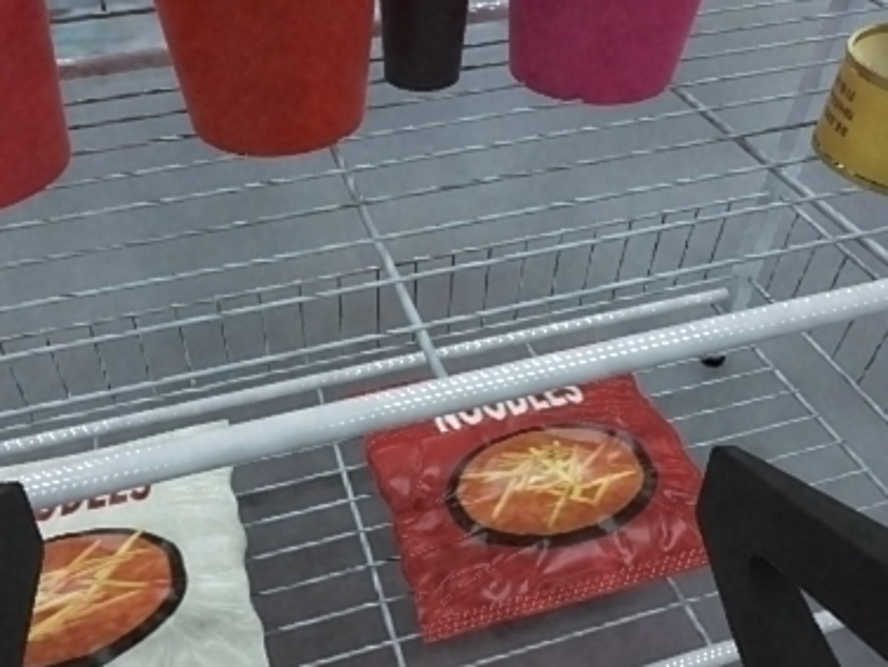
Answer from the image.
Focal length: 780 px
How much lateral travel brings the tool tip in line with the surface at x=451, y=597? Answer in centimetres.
Approximately 5.2 cm to the right.
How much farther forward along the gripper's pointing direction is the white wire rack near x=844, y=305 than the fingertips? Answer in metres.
0.111 m.
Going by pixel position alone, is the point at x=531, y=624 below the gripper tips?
Yes.
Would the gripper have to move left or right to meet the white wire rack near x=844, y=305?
Right, that's it.
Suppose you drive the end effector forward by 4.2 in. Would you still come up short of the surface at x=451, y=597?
Yes
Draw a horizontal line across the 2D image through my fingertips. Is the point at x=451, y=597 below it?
Yes.
